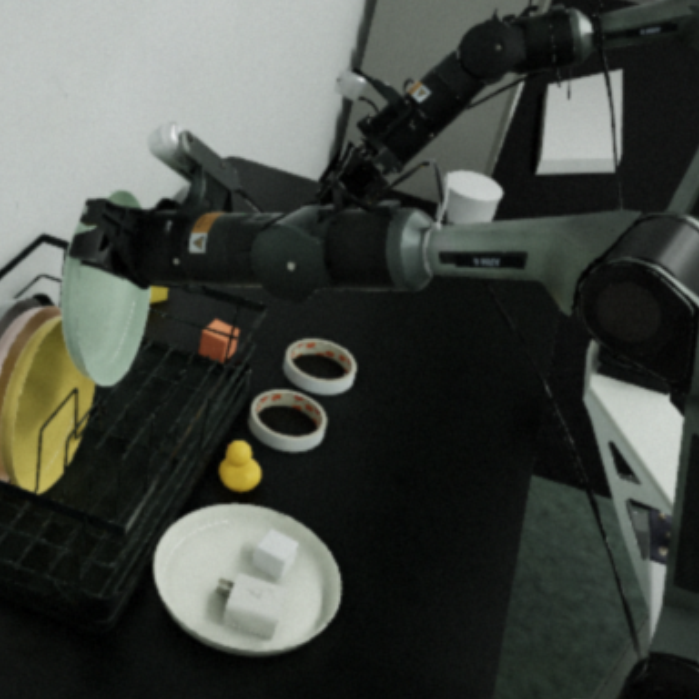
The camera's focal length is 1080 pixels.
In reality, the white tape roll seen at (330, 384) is 9.0 cm wide.
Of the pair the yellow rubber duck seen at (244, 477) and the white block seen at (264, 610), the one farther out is the yellow rubber duck.
